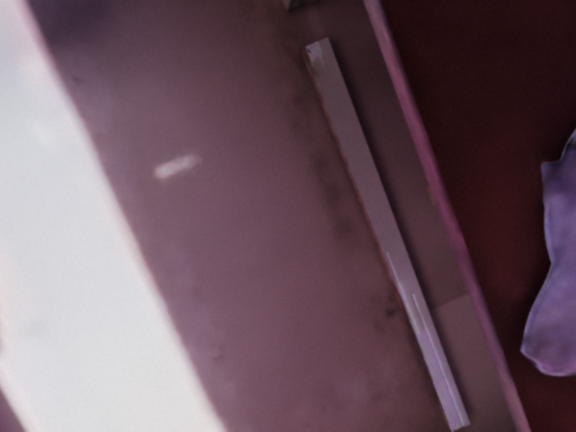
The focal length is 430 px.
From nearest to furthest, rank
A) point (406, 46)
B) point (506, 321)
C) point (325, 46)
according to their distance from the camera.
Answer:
point (406, 46) → point (506, 321) → point (325, 46)

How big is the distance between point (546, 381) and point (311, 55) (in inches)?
32.88

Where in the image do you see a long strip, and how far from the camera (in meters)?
(395,261), 1.004 meters

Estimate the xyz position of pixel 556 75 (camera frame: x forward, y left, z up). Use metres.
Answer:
(0.208, -0.137, 0.072)

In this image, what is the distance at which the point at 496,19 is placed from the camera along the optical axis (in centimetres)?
20.2

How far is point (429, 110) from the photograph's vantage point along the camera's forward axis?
20.5 centimetres

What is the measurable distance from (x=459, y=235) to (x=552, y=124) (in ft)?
0.245

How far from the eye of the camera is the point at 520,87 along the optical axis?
207 mm

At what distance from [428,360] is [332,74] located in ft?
2.377

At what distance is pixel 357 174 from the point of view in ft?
3.186

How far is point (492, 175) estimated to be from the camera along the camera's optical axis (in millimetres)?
211

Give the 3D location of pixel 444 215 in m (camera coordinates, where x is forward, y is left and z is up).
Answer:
(0.224, -0.084, 0.000)

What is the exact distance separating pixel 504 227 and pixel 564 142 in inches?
2.14

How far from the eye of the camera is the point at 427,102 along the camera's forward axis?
0.204 meters

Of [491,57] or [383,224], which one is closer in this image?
[491,57]

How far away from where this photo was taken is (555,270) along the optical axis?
0.688 ft

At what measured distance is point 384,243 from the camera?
39.22 inches

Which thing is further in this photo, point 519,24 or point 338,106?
point 338,106
